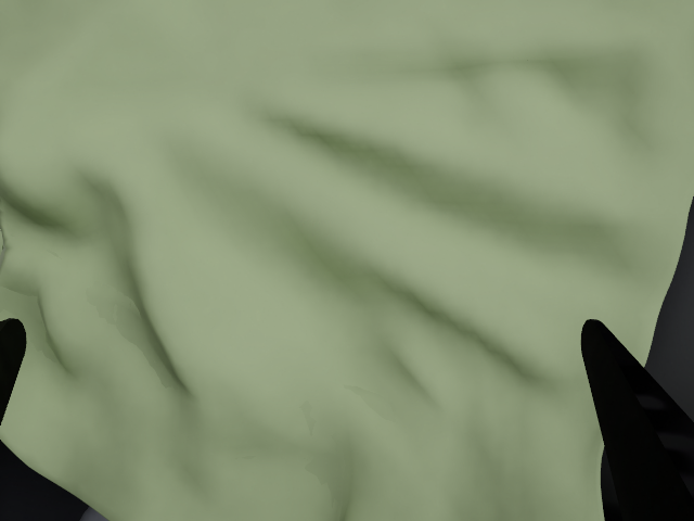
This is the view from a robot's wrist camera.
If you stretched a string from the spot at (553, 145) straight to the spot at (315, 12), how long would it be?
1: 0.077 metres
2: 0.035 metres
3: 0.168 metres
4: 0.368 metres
1
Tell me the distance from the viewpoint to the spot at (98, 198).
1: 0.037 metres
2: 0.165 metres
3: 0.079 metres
2
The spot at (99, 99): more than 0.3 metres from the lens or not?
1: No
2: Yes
1
